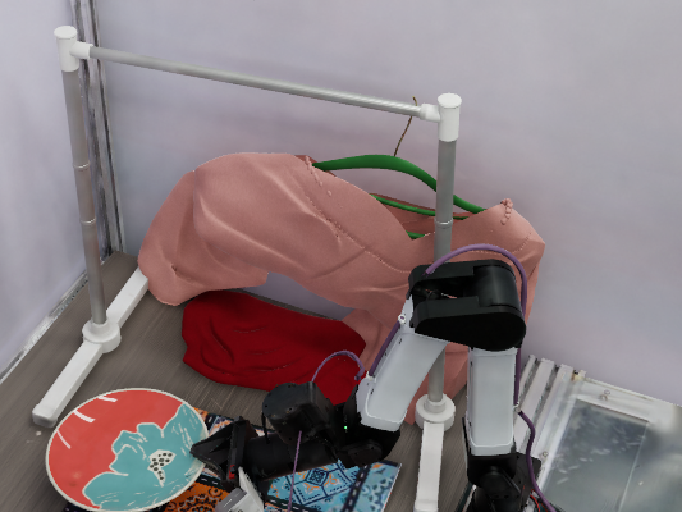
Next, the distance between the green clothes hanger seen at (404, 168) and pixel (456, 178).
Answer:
~0.20 meters
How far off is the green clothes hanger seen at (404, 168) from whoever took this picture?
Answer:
~1.64 meters
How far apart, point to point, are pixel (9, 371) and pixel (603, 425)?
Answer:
~0.90 meters
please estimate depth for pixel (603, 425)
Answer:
~1.87 meters
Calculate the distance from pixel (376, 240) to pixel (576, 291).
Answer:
~0.36 meters
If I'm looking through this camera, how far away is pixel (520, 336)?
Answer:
~1.46 meters
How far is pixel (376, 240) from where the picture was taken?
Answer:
~1.68 meters
